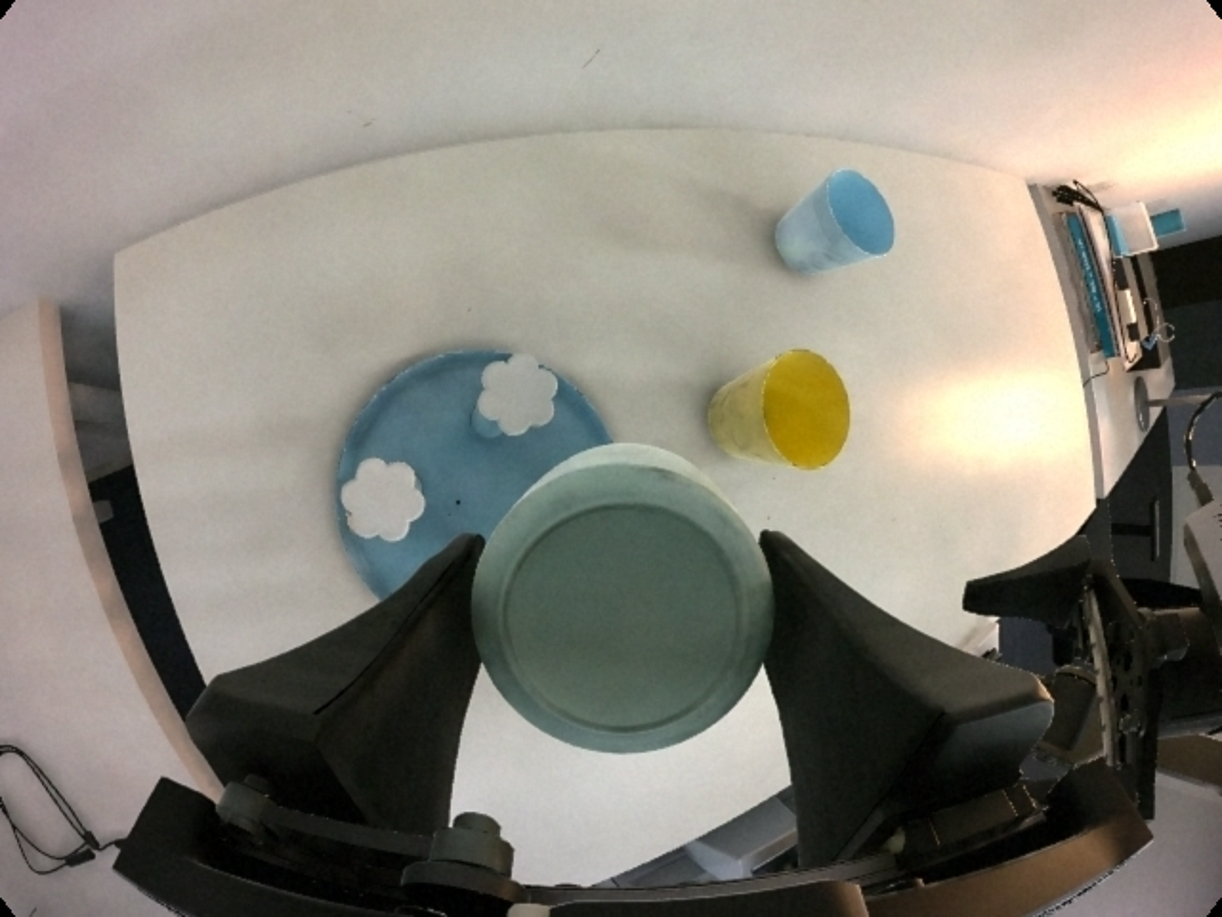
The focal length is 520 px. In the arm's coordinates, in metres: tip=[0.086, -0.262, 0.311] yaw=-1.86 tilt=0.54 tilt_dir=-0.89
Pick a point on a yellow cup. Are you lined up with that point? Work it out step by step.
Yellow cup: at (814, 409)
Spot straight below the gripper: (503, 503)
Gap right in the picture ≈ 0.208 m
Gap up in the picture ≈ 0.063 m
Picture right, in the arm's axes = (cos(yaw), sin(yaw)) = (cos(-1.86), sin(-1.86)) = (-0.285, -0.958)
Picture up, in the arm's axes = (-sin(yaw), cos(yaw)) = (0.958, -0.285)
Move = gap right × picture right + gap up × picture up = 0.208 × (-0.285, -0.958) + 0.063 × (0.958, -0.285) = (0.001, -0.217) m
Target = tip + move = (0.086, -0.262) + (0.001, -0.217) = (0.087, -0.479) m
Length of the move = √(0.001² + (-0.217)²) = 0.217 m
Lined up (within 0.02 m)? 0.217 ≥ 0.02, so no
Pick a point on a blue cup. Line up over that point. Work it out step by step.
Blue cup: at (841, 218)
Spot straight below the gripper: (503, 503)
Gap right in the picture ≈ 0.272 m
Gap up in the picture ≈ 0.236 m
Picture right, in the arm's axes = (cos(yaw), sin(yaw)) = (cos(-1.86), sin(-1.86)) = (-0.285, -0.958)
Picture up, in the arm's axes = (-sin(yaw), cos(yaw)) = (0.958, -0.285)
Move = gap right × picture right + gap up × picture up = 0.272 × (-0.285, -0.958) + 0.236 × (0.958, -0.285) = (0.149, -0.328) m
Target = tip + move = (0.086, -0.262) + (0.149, -0.328) = (0.235, -0.590) m
Length of the move = √(0.149² + (-0.328)²) = 0.360 m
Lined up already (within 0.02 m)? 0.360 ≥ 0.02, so no
